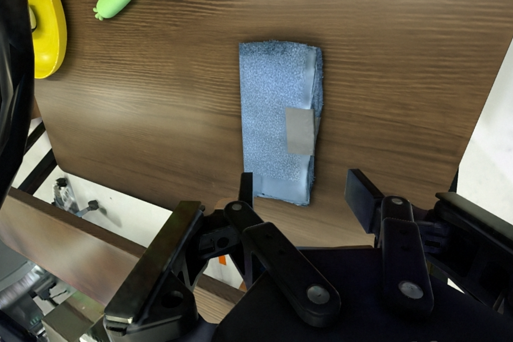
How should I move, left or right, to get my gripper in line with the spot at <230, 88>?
Left!
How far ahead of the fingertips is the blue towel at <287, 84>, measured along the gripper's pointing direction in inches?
About 4.3 in.
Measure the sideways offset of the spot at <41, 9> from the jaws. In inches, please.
Maybe 12.6 in left.
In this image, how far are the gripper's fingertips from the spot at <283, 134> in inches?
I estimate 4.4 in.
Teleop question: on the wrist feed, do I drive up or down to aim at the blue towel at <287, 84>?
Shift up, then it points at the blue towel at <287, 84>.
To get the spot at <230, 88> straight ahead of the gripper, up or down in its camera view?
Up from the camera's view.
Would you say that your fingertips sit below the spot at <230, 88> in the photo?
Yes.
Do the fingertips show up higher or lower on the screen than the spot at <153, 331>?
The fingertips are higher in the 2D image.
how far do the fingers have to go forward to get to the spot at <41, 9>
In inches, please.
11.1 in.
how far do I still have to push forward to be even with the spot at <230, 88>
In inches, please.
Approx. 6.2 in.
